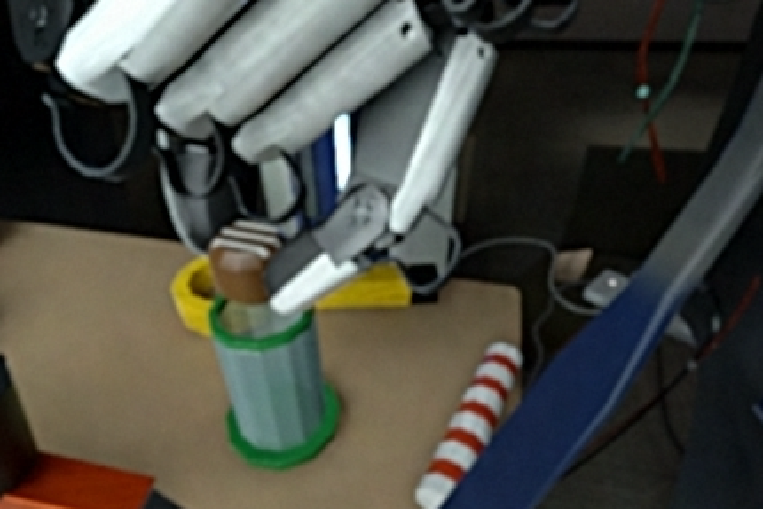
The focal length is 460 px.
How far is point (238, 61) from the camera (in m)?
0.084
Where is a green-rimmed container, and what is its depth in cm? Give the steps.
Position in the image: (284, 389)
Endpoints: (227, 387), (322, 370)
Size in the image = √((322 − 227)² + (387 − 370)²) = 97 px
Physical size ≈ 3.7 cm
Depth = focal length × physical size / size in the image = 460 × 3.7 / 97 = 17.5 cm
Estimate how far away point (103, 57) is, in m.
0.073
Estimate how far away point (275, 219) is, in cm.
10.9
